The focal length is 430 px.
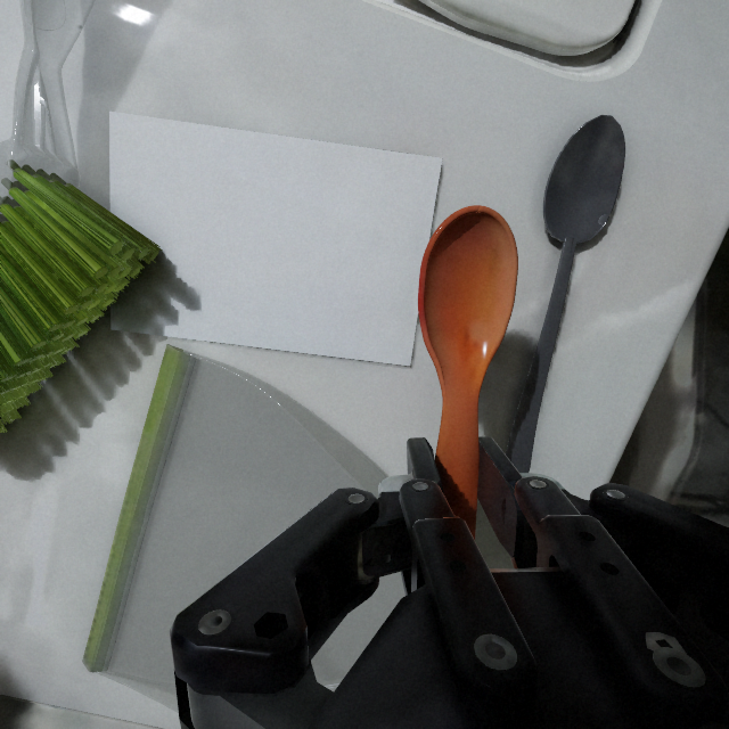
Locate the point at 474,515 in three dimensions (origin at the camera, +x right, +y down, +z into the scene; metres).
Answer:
(0.042, 0.058, 0.163)

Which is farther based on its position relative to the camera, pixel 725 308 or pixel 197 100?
pixel 725 308

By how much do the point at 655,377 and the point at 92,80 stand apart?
0.999ft

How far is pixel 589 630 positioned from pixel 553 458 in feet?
0.56

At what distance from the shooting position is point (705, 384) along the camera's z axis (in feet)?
3.82

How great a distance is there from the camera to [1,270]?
0.572 ft

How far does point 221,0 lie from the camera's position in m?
0.18

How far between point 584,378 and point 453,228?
132mm

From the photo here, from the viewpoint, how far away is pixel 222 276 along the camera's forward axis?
0.21 m

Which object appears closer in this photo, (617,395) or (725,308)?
(617,395)

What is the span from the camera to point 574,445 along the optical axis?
9.08 inches

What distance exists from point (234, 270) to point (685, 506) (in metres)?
1.52

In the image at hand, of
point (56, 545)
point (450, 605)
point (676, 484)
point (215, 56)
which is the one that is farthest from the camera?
point (676, 484)

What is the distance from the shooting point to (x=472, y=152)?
0.647ft

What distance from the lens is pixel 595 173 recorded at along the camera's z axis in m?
0.20

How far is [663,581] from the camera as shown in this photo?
11.0cm

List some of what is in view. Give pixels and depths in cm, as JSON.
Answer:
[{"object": "paper slip", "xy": [333, 229], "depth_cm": 20.2}, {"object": "dark grey spoon", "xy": [601, 152], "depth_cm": 19.0}, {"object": "orange utensil", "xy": [480, 302], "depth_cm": 15.0}]

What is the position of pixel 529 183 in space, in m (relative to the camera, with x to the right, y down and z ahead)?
(0.078, -0.085, 0.201)
